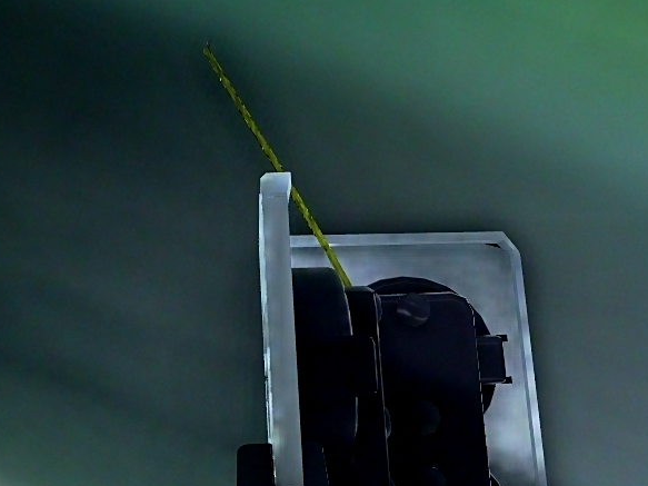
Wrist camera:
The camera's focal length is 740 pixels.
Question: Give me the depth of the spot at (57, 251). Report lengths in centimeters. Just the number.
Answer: 24.3

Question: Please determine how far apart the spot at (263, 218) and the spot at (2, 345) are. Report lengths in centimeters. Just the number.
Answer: 12.6

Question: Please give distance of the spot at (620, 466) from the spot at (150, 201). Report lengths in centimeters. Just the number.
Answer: 17.3

